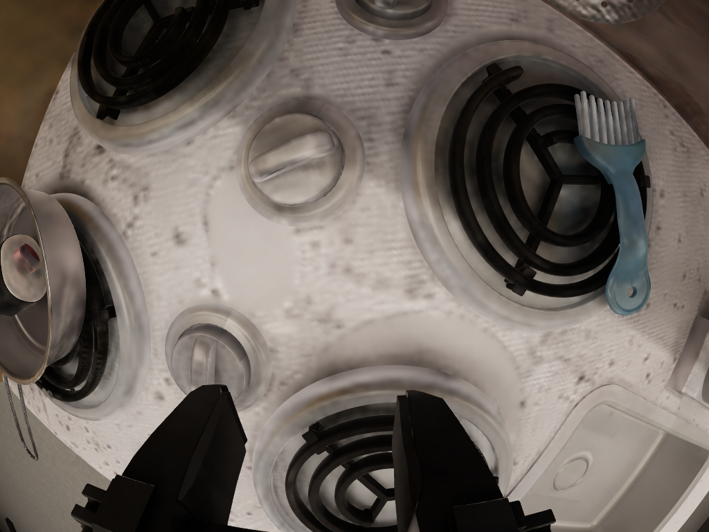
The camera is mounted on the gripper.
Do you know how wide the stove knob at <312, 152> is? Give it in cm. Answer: 3.6 cm
